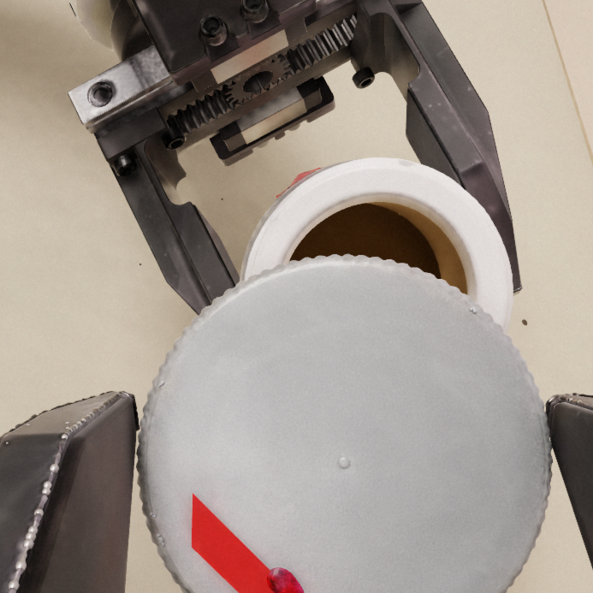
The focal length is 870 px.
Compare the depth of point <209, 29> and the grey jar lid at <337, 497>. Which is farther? Point <209, 29>
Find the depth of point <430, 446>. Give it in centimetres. 10.3 centimetres
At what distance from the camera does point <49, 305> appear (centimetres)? 27.2 centimetres
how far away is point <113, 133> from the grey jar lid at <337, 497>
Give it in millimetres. 130 millimetres
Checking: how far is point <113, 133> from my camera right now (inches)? 8.1 inches
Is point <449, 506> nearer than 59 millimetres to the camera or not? Nope
